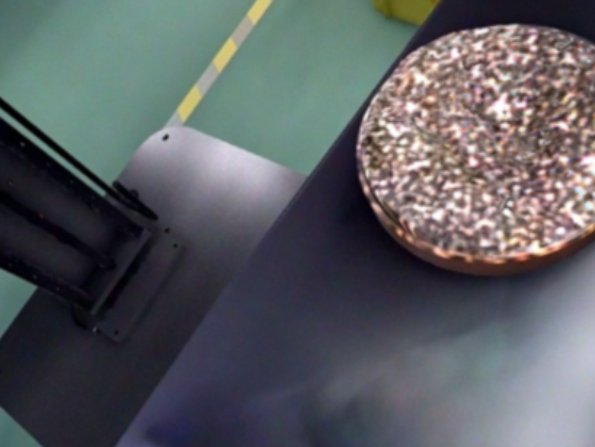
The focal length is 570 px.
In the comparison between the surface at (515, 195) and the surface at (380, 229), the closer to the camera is the surface at (515, 195).
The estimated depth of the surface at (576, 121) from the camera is 27 cm.
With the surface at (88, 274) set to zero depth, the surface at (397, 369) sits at -55 cm.
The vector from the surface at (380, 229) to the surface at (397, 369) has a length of 8 cm.
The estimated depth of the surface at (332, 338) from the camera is 29 cm.
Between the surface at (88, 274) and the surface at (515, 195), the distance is 69 cm.
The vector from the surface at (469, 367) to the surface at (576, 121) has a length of 13 cm.
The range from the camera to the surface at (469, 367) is 26 cm.
